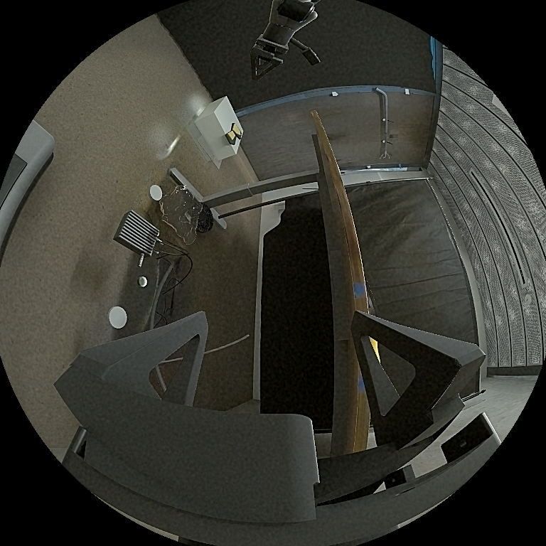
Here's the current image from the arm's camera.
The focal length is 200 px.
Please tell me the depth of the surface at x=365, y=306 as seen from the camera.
About 32.3 cm.
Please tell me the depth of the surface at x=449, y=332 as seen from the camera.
About 76.1 cm.
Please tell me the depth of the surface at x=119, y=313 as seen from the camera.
About 38.8 cm.
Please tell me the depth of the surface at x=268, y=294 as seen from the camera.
About 116.3 cm.
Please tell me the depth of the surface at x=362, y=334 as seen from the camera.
About 9.9 cm.
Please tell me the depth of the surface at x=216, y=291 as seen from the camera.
About 136.0 cm.
